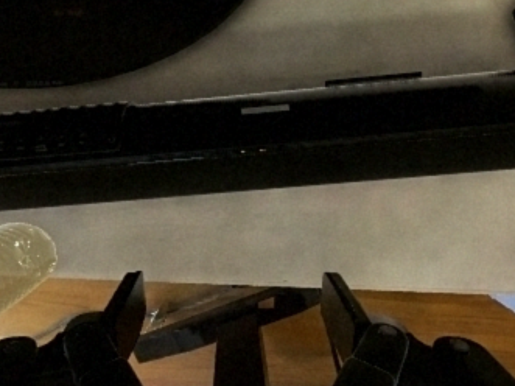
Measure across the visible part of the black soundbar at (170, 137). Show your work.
Physical size ≈ 6.5 cm
Edges: (167, 101), (175, 197)
Apparent size = sqrt((175 - 167)^2 + (197 - 101)^2) = 96 px
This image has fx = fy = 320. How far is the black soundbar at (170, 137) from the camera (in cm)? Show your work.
Depth = focal length * physical size / apparent size = 320 * 6.5 / 96 = 21.7 cm
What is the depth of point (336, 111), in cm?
19.6
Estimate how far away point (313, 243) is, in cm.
29.9
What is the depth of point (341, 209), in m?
0.292
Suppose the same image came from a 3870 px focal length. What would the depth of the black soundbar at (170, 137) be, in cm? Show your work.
Depth = focal length * physical size / apparent size = 3870 * 6.5 / 96 = 262.0 cm
